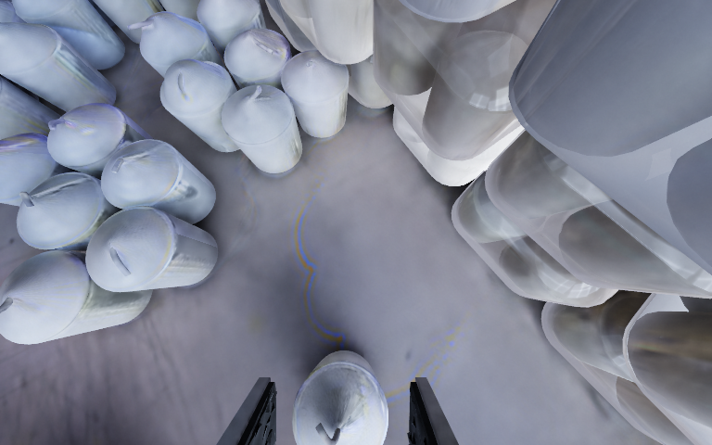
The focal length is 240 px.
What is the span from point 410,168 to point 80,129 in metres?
0.176

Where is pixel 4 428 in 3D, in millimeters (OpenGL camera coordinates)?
(-178, -105, -120)

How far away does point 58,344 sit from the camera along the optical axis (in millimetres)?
130

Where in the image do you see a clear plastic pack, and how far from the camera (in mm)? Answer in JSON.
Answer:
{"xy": [555, 285], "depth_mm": 105}

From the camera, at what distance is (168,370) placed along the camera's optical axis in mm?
127

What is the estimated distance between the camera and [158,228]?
105 mm

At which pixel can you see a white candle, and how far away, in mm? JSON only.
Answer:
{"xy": [132, 176], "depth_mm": 108}

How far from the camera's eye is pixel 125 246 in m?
0.098

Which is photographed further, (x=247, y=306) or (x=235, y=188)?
(x=235, y=188)

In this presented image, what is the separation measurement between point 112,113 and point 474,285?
0.218m

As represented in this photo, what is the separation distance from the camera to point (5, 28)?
12.7 centimetres

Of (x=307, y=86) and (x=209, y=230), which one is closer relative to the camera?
(x=307, y=86)

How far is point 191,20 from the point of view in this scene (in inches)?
5.46

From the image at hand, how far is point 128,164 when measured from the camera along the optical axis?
107 millimetres

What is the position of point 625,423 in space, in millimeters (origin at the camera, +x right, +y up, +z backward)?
(138, -103, -121)

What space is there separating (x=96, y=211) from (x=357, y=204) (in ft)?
0.427

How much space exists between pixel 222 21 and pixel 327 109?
3.24 inches

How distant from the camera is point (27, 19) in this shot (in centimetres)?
14.6
